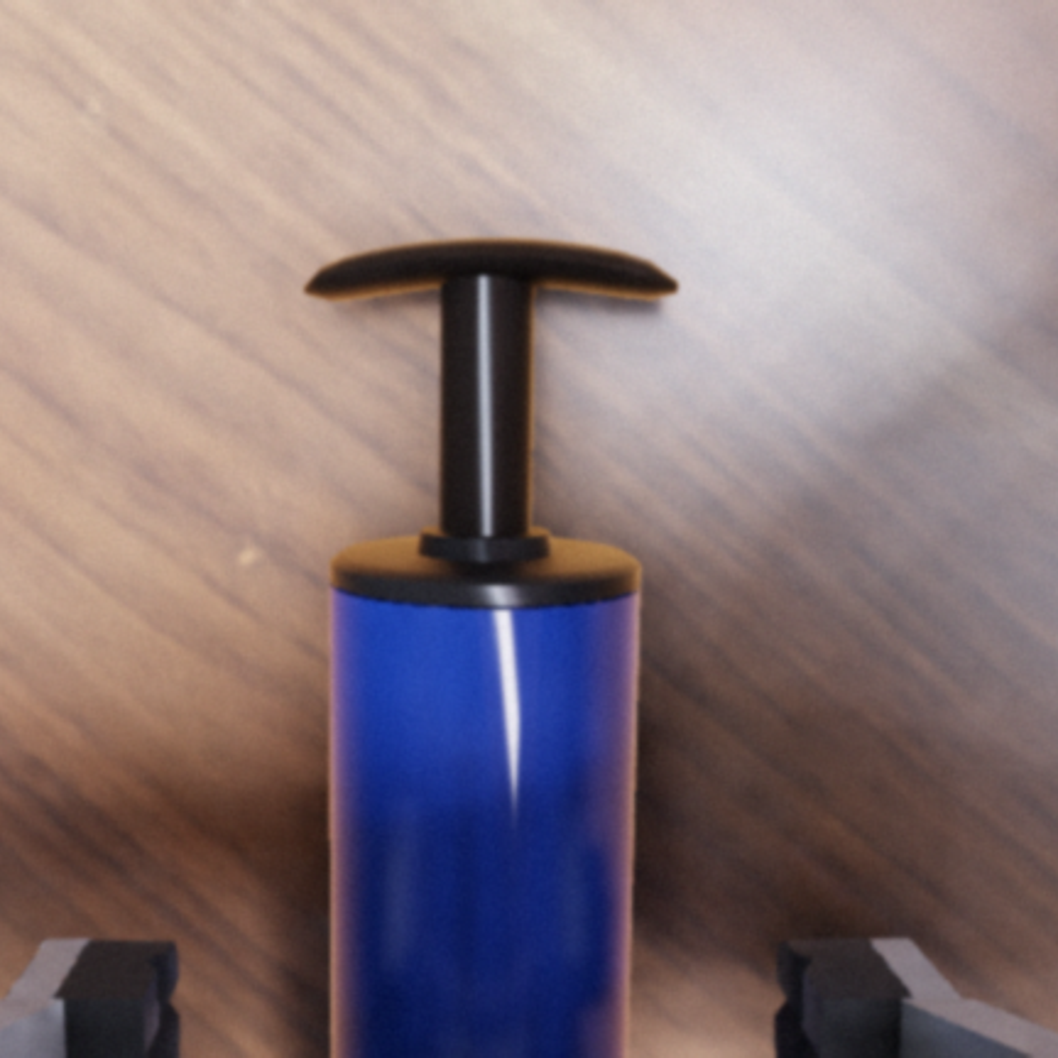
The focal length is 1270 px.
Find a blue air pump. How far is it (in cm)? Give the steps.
Location: (540, 848)
Edges: (330, 647), (638, 647)
Size in pixels = 638 - 330 = 308 px
Actual size ~ 3.4 cm
Depth = focal length * actual size / size in pixels = 1270 * 3.4 / 308 = 14.0 cm
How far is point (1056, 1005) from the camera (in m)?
0.16
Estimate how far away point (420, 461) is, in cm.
16.7
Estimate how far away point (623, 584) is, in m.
0.14
